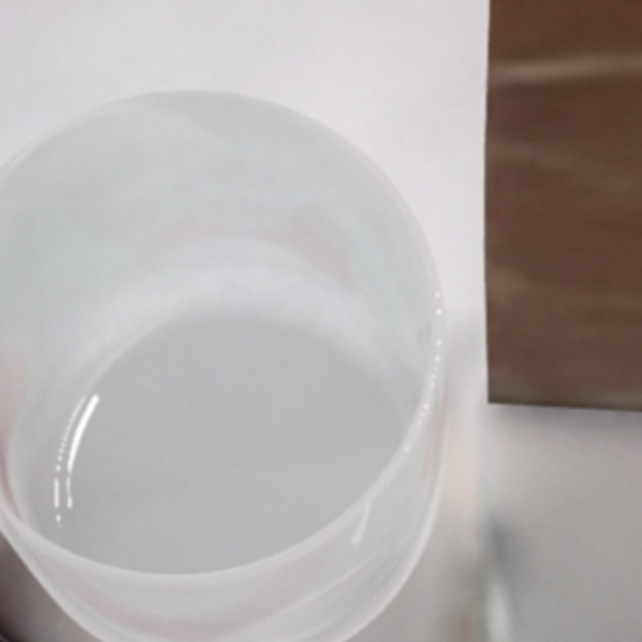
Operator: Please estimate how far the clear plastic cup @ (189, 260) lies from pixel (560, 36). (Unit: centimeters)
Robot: Just about 13.4 cm.
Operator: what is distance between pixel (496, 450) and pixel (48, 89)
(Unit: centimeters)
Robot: Best guess: 9.2 cm.
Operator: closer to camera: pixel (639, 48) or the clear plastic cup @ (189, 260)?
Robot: Pixel (639, 48), I think.
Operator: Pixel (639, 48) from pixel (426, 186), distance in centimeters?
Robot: Roughly 14.2 cm in a straight line.
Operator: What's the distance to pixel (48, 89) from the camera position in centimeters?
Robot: I'd say 53.0 cm.
